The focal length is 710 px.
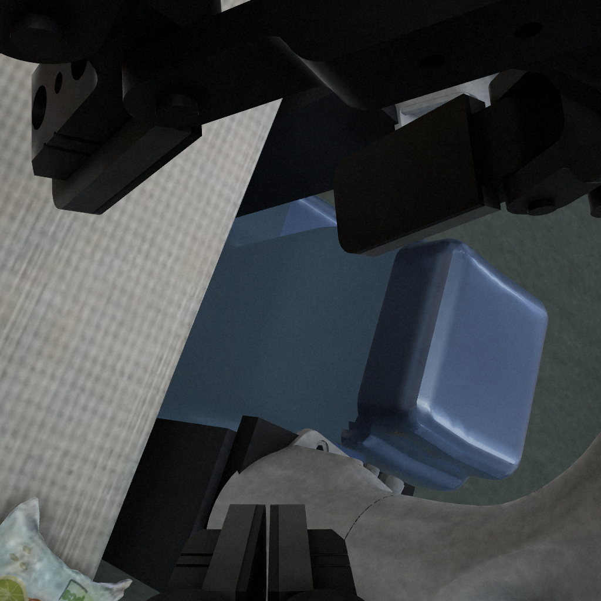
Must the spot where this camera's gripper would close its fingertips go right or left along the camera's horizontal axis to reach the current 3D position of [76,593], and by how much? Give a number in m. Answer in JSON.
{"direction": "left", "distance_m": 0.146}

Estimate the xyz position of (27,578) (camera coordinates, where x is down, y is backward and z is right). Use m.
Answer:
(0.180, -0.462, -0.177)

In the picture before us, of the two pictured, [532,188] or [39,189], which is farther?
[39,189]

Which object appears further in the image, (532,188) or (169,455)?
(169,455)

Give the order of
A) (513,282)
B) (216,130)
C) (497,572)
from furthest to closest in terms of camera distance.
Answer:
1. (513,282)
2. (216,130)
3. (497,572)

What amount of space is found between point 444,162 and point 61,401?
1.465ft

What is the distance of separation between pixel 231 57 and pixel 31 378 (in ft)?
1.576

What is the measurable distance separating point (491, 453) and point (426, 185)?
0.685 metres

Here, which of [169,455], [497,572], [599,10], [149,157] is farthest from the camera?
[169,455]

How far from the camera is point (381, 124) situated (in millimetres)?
736

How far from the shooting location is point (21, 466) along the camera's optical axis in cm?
50.2

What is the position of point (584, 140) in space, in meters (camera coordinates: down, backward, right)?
(-0.024, -0.107, 0.042)

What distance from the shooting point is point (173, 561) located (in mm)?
582

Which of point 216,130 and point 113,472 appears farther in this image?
point 216,130

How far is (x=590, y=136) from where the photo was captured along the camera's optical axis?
0.105 meters

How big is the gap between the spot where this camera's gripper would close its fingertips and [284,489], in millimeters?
426

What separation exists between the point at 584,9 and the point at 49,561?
0.497 metres

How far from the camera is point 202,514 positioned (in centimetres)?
58.8

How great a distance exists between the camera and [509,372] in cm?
79.7

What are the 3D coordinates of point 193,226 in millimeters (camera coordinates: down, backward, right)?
(-62, -598, -90)

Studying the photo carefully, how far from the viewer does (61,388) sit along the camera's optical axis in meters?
0.522

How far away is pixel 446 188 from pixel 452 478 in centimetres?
76.0

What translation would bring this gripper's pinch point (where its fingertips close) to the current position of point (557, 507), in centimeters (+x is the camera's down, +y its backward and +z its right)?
(5.7, -23.4, 13.9)

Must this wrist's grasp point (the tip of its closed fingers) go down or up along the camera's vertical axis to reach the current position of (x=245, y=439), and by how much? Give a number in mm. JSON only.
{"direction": "down", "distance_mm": 66}

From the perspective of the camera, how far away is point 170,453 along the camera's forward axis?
0.663m

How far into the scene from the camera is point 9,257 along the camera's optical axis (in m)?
0.506

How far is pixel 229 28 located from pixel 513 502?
391mm
